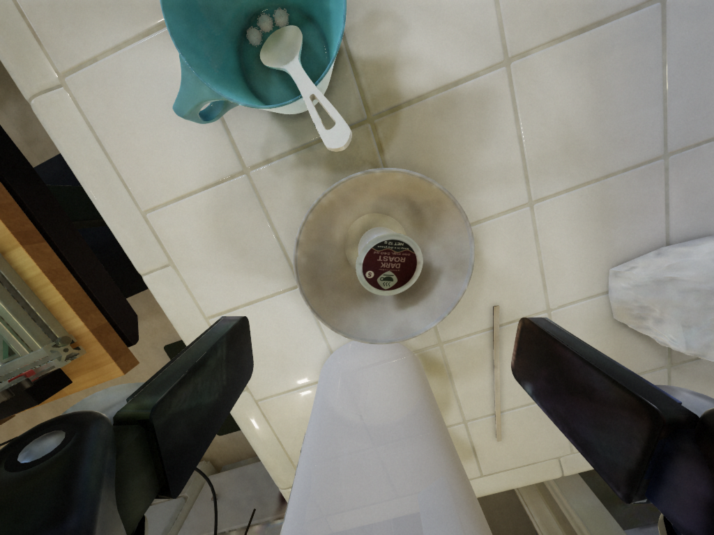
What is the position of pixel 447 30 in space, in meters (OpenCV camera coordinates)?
(0.068, -0.176, 0.183)

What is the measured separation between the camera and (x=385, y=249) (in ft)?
0.57

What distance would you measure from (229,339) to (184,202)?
208 mm

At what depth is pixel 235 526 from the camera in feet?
3.77

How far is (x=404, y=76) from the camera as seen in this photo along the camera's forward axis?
191 millimetres

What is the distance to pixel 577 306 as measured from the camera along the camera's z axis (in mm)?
246

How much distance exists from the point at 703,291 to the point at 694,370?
139 mm

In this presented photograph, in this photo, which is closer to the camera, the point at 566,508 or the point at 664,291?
the point at 664,291

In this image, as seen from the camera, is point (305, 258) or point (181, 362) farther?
point (305, 258)

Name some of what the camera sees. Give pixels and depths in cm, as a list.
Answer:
- small coffee pod [383,272]: 18.2 cm
- white plastic spoon [284,39]: 17.6 cm
- wooden skewer [496,382]: 26.6 cm

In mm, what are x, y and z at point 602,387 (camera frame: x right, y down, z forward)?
(51, 25, 51)

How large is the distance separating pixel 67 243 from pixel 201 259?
1.227 ft

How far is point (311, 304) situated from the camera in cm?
18.2

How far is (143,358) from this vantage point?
1.35 m

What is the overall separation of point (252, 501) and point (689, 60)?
1.85 meters

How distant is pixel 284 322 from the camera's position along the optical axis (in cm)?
25.2

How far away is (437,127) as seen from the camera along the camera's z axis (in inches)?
7.92

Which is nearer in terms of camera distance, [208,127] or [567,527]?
[208,127]
